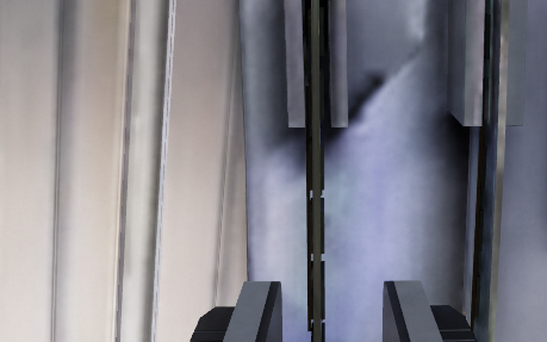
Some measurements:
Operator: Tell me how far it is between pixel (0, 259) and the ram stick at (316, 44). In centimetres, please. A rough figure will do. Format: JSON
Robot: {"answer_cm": 10}
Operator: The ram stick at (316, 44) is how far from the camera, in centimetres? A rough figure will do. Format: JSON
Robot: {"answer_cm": 15}
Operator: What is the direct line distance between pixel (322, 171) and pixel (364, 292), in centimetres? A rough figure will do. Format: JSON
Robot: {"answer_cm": 4}
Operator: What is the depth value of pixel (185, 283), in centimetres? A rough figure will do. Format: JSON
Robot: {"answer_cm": 20}
